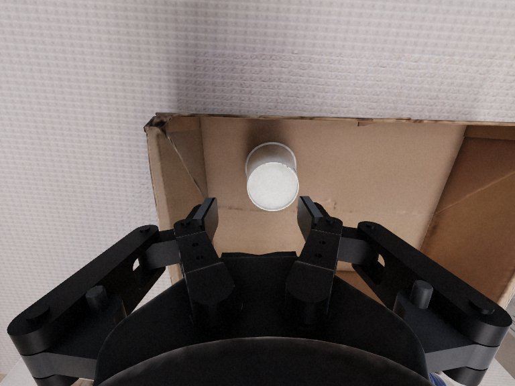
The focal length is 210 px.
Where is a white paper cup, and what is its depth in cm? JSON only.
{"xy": [268, 165], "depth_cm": 21.0}
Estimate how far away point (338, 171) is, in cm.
29.3
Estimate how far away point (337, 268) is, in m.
0.35
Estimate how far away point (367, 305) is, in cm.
6.2
